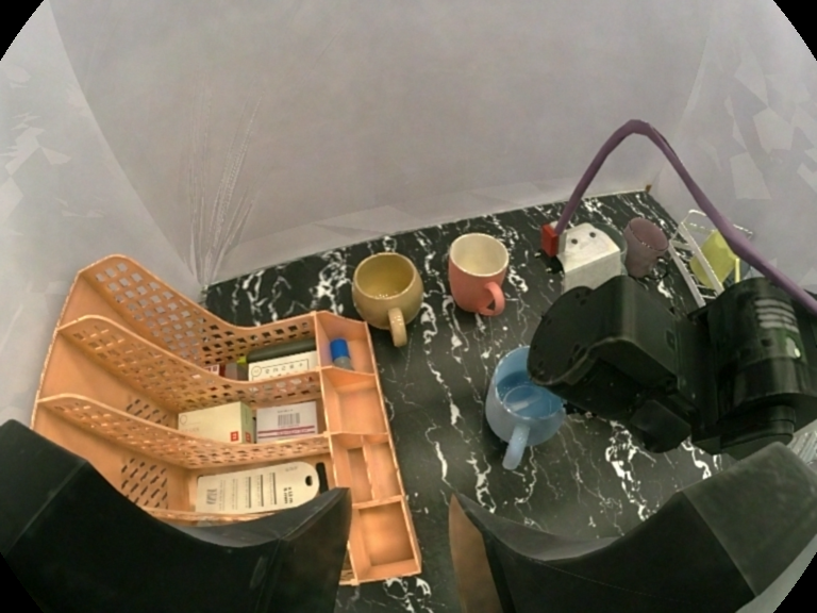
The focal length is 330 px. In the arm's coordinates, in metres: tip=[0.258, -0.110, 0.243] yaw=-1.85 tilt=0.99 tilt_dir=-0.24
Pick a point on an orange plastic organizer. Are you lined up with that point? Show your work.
Orange plastic organizer: pixel (380, 527)
Spot straight below the gripper: (419, 500)
Offset right in the image ~ -0.047 m
Offset up in the image ~ -0.036 m
Image right, in the arm's axes = (cos(yaw), sin(yaw)) = (cos(-1.85), sin(-1.85)) = (-0.276, -0.961)
Image up, in the arm's axes = (-sin(yaw), cos(yaw)) = (0.961, -0.276)
Move = offset right * image right + offset up * image up = -0.047 * (-0.276, -0.961) + (-0.036) * (0.961, -0.276) = (-0.022, 0.055) m
Goal = tip + move = (0.258, -0.110) + (-0.022, 0.055) = (0.236, -0.055) m
Length of the move = sqrt((-0.022)**2 + 0.055**2) = 0.059 m
Lined up (within 0.02 m)? 0.059 >= 0.02, so no
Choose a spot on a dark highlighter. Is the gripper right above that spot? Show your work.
Dark highlighter: pixel (279, 351)
Spot straight below the gripper: (419, 500)
Offset right in the image ~ -0.193 m
Offset up in the image ~ 0.188 m
Image right, in the arm's axes = (cos(yaw), sin(yaw)) = (cos(-1.85), sin(-1.85)) = (-0.276, -0.961)
Image up, in the arm's axes = (-sin(yaw), cos(yaw)) = (0.961, -0.276)
Move = offset right * image right + offset up * image up = -0.193 * (-0.276, -0.961) + 0.188 * (0.961, -0.276) = (0.234, 0.134) m
Goal = tip + move = (0.258, -0.110) + (0.234, 0.134) = (0.492, 0.024) m
Length of the move = sqrt(0.234**2 + 0.134**2) = 0.270 m
Lined up (within 0.02 m)? 0.270 >= 0.02, so no
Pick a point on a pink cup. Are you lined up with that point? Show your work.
Pink cup: pixel (466, 255)
Spot straight below the gripper: (419, 500)
Offset right in the image ~ 0.079 m
Offset up in the image ~ 0.338 m
Image right, in the arm's axes = (cos(yaw), sin(yaw)) = (cos(-1.85), sin(-1.85)) = (-0.276, -0.961)
Image up, in the arm's axes = (-sin(yaw), cos(yaw)) = (0.961, -0.276)
Move = offset right * image right + offset up * image up = 0.079 * (-0.276, -0.961) + 0.338 * (0.961, -0.276) = (0.303, -0.169) m
Goal = tip + move = (0.258, -0.110) + (0.303, -0.169) = (0.561, -0.279) m
Length of the move = sqrt(0.303**2 + (-0.169)**2) = 0.347 m
Lined up (within 0.02 m)? 0.347 >= 0.02, so no
